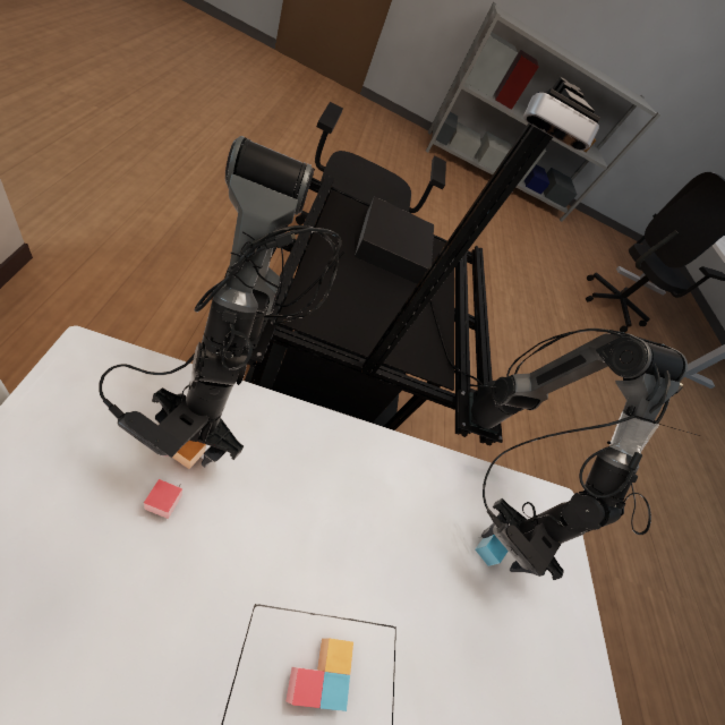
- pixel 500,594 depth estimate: 77 cm.
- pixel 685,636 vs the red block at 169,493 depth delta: 117 cm.
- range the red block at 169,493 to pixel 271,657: 29 cm.
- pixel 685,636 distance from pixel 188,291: 280 cm.
